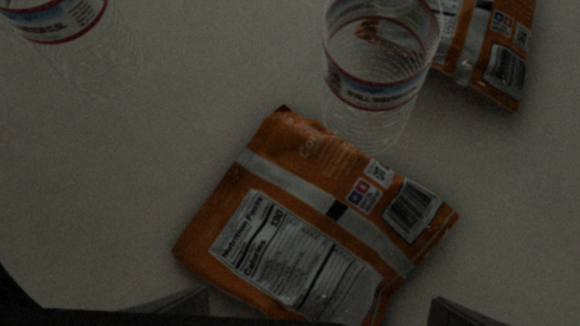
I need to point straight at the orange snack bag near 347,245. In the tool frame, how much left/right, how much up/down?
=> The gripper should go 18mm to the right and 136mm down.
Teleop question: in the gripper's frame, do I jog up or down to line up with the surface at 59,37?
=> For pointing at the surface at 59,37, the required vertical shift in the gripper frame is down.
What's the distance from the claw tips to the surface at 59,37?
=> The surface at 59,37 is 263mm away.
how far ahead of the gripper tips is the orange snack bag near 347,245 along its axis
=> Close to 158mm.
